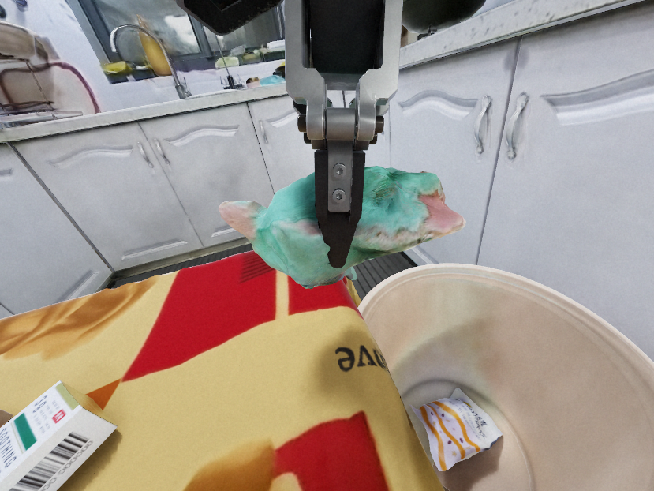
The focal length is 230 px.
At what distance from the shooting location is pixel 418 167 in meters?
0.732

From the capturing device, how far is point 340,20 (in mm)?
73

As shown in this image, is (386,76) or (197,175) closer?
(386,76)

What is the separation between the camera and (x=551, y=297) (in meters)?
0.273

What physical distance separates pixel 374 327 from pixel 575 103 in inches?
17.52

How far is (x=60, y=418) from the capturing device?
153mm

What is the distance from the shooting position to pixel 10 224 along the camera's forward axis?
90.3cm

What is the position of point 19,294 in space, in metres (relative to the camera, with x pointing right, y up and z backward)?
(-1.086, -0.163, -0.882)

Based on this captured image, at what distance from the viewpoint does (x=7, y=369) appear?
24.2 cm

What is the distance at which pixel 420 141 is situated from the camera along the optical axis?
68.4 centimetres

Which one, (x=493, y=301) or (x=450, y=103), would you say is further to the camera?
(x=450, y=103)

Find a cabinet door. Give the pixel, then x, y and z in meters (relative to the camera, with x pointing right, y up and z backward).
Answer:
(127, 173), at (-0.924, 0.347, -1.105)

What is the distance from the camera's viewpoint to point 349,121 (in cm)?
7.3

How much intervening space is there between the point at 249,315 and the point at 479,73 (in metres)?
0.603

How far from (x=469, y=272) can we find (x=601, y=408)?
173 mm

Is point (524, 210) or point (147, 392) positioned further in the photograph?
point (524, 210)

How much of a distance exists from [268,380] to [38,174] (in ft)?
4.981

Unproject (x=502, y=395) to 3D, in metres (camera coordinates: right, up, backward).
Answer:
(0.290, -0.242, -0.388)
